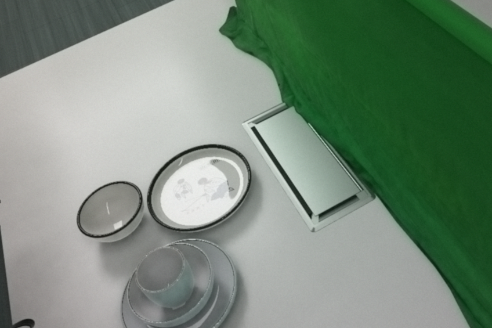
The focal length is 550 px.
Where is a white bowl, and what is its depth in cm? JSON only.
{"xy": [110, 224], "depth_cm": 94.8}
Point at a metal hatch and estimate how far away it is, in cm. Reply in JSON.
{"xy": [321, 170], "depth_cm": 94.4}
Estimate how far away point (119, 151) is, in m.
1.083
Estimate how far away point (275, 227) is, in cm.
88.6
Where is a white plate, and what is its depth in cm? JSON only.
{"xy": [183, 199], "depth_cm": 95.1}
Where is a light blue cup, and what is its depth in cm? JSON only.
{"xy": [168, 265], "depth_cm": 82.4}
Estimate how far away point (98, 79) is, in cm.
126.2
